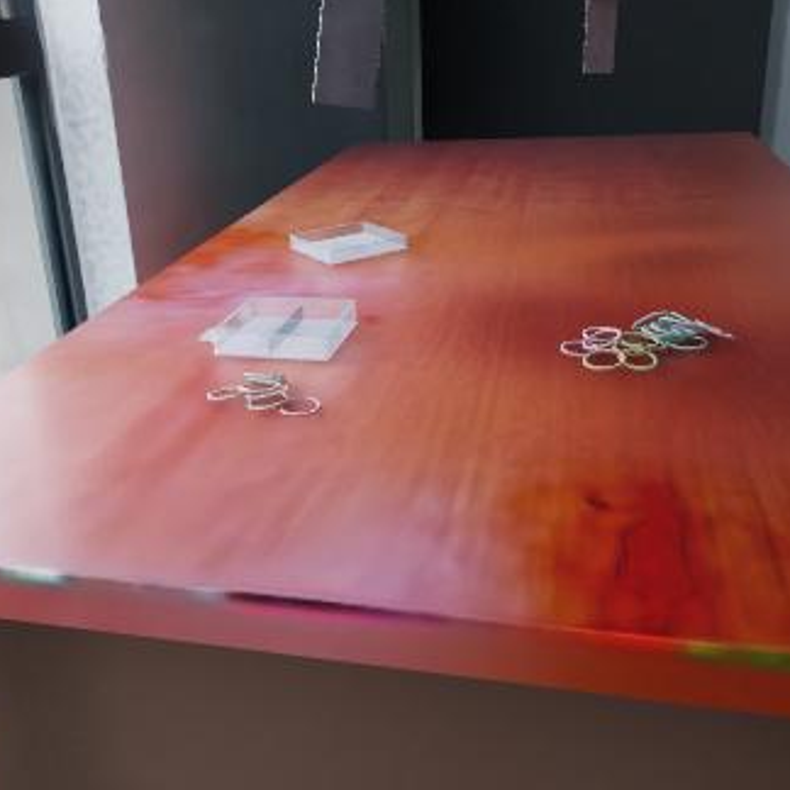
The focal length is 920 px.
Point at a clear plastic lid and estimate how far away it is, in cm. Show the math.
Pixel: (332, 240)
Edge pixels: (300, 251), (402, 232)
Apparent size = √((402 − 300)² + (251 − 232)²) = 104 px
True size ≈ 8.0 cm
Distance = focal length × true size ÷ apparent size = 920 × 8.0 ÷ 104 = 70.8 cm
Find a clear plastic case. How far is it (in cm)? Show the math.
Pixel: (271, 330)
Edge pixels: (214, 329), (353, 329)
Apparent size = 353 − 214 = 139 px
True size ≈ 7.9 cm
Distance = focal length × true size ÷ apparent size = 920 × 7.9 ÷ 139 = 52.3 cm
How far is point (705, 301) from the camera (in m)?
0.545
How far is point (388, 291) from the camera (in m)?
0.603
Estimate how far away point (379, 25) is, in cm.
35.3
